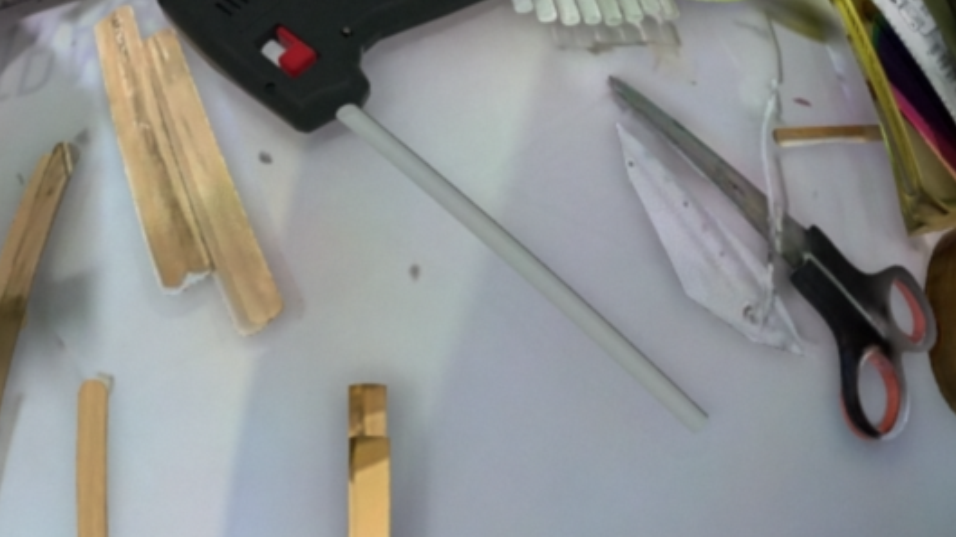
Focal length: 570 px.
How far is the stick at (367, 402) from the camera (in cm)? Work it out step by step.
Real size ≈ 1.4 cm
Opposite edges: (367, 383), (367, 435)
Apparent size = 435 − 383 = 52 px
Distance from the camera = focal length × real size ÷ apparent size = 570 × 1.4 ÷ 52 = 15.3 cm
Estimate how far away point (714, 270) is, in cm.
17.2
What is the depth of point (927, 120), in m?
0.17
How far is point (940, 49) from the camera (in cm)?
16.6
